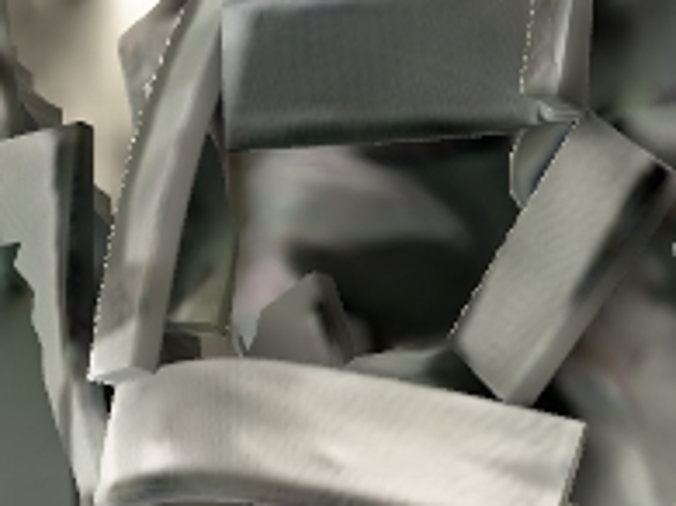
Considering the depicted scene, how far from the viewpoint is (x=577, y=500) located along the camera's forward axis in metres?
0.529

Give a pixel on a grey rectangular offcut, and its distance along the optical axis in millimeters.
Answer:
[528, 275], 521 millimeters

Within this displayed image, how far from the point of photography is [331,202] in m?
0.571

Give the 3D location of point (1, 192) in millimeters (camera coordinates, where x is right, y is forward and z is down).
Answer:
(-75, 607, -14)

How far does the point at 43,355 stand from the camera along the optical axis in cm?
59.0

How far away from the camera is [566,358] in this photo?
1.731 feet

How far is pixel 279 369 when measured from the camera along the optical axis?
0.531m

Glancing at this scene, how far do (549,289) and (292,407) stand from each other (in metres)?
0.055

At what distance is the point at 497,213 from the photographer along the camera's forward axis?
0.560 m

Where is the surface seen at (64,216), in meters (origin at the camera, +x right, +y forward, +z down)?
(-0.060, 0.593, -0.008)

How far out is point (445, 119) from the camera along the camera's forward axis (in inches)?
21.59

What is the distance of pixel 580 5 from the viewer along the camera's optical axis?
0.493 m
